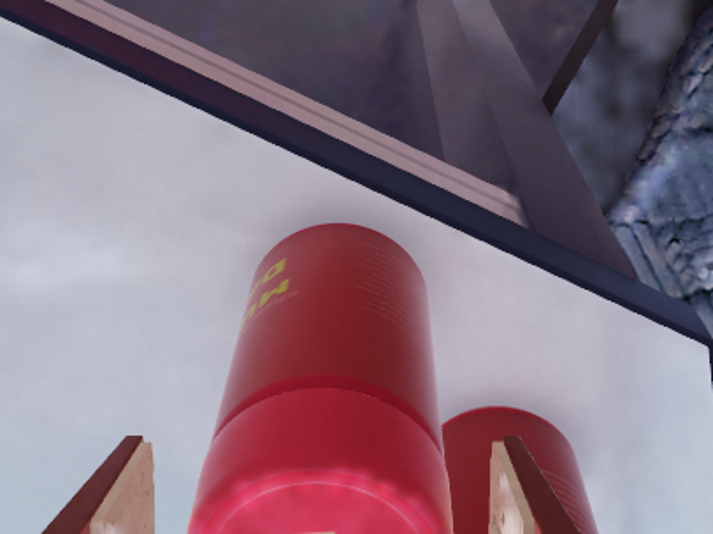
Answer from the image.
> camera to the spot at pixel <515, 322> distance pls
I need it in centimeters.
roughly 27.5cm
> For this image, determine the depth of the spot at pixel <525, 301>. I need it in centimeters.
roughly 27.2cm
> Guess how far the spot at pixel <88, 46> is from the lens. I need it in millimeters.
roughly 246mm
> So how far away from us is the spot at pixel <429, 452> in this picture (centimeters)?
roughly 18.6cm
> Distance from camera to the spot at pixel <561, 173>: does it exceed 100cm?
no
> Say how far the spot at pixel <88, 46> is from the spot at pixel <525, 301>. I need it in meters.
roughly 0.131m
